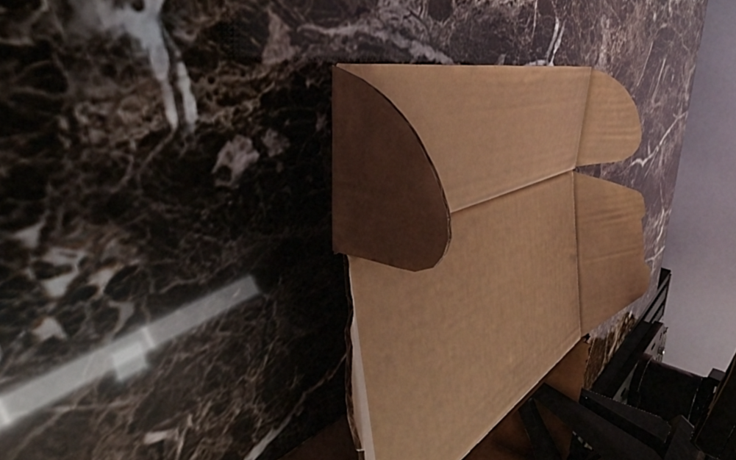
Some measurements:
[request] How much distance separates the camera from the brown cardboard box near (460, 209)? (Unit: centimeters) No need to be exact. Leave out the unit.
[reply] 20
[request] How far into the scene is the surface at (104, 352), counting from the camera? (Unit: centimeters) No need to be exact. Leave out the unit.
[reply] 14
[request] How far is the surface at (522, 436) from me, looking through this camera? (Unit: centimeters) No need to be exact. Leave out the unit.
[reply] 33
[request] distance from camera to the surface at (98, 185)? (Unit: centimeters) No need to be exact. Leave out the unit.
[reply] 13
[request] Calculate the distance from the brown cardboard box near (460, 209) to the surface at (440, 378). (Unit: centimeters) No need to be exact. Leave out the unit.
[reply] 6
